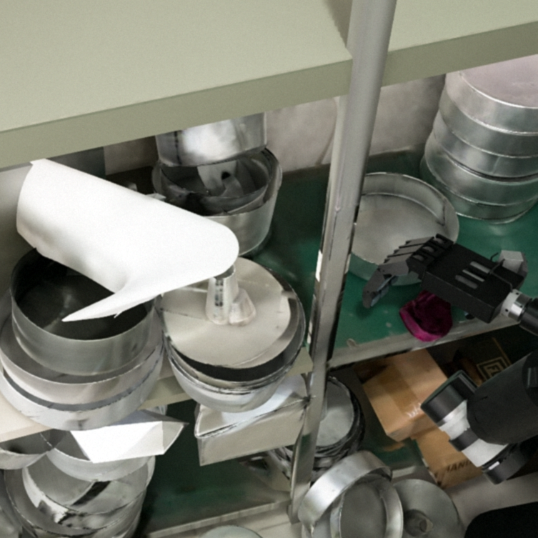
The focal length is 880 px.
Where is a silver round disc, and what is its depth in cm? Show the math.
Position in the image: (232, 317)
Edge pixels: (175, 347), (292, 289)
Size in the image = sqrt((292 - 175)**2 + (347 - 289)**2) = 131 px
Real size ~ 20.6 cm
Depth = focal length * real size / size in the image = 880 * 20.6 / 131 = 138.4 cm
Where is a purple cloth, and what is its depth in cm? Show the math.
Position in the image: (419, 311)
Edge pixels: (415, 299), (445, 335)
Size in the image = sqrt((445 - 415)**2 + (335 - 299)**2) = 47 px
Real size ~ 8.7 cm
Depth = focal length * real size / size in the image = 880 * 8.7 / 47 = 162.9 cm
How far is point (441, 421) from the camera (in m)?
1.137
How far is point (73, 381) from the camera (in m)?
1.383
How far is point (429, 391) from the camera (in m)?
1.951
